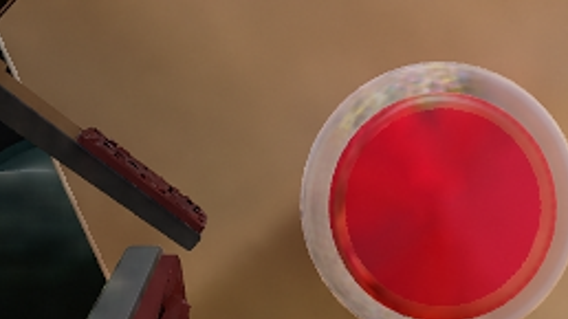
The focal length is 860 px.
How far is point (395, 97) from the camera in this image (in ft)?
0.576

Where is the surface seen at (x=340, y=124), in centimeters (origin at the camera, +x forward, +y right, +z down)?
(18.1, 1.2, -0.7)

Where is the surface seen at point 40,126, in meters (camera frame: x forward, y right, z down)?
(0.228, -0.060, -0.009)

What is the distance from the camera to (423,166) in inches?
5.71

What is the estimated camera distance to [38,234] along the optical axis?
0.626 metres

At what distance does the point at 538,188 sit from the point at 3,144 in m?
0.797

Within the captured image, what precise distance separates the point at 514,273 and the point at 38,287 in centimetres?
50.7

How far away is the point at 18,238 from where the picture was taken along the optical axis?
1.966 feet

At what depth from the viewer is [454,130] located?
0.473ft

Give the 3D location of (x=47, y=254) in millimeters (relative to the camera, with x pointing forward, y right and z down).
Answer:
(625, -156, 62)

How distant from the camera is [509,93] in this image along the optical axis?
17.5cm

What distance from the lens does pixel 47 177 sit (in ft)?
2.409

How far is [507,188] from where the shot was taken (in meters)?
0.142

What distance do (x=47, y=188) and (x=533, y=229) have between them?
599 millimetres

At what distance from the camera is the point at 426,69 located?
0.180 m

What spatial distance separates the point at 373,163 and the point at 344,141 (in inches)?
1.22

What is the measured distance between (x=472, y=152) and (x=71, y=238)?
55.7 cm
